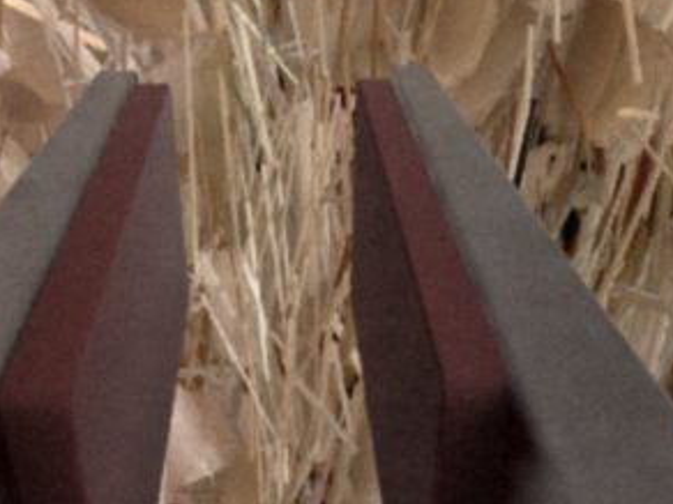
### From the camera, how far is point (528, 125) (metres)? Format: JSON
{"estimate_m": 0.142}

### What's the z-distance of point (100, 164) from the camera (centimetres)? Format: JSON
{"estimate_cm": 5.4}

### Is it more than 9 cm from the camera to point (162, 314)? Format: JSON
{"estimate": false}

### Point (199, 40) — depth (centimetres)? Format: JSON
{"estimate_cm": 12.6}

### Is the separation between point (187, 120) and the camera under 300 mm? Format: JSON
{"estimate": true}

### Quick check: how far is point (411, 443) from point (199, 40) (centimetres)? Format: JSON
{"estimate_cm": 9.6}

